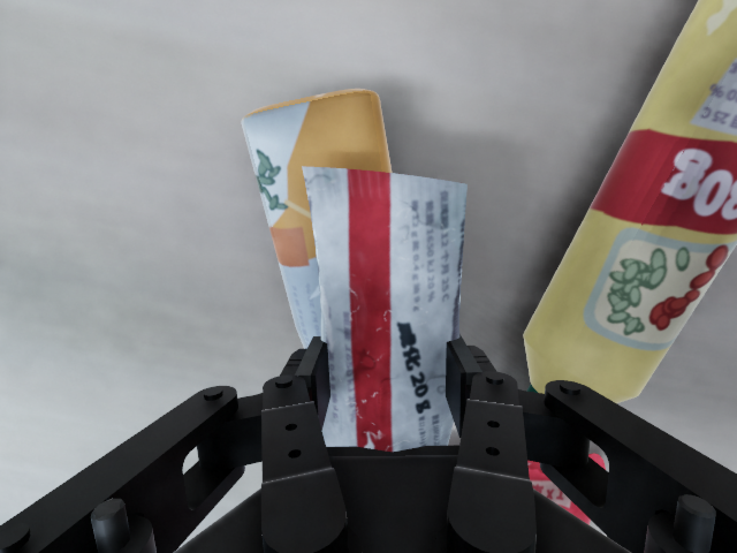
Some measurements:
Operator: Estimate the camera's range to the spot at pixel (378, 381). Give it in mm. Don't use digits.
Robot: one hundred forty-two millimetres
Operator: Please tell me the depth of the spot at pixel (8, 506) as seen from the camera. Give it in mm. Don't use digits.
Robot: two hundred seventy-four millimetres
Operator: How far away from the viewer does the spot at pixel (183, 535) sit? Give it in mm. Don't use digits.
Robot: eighty-nine millimetres
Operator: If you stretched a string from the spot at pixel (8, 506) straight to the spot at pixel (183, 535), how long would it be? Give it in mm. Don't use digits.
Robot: three hundred millimetres
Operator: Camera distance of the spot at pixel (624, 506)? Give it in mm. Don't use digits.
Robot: eighty-one millimetres
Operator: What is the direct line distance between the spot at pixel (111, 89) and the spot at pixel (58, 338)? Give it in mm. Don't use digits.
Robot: one hundred fifty millimetres
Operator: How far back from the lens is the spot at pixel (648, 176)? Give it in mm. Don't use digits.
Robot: one hundred fifty-eight millimetres
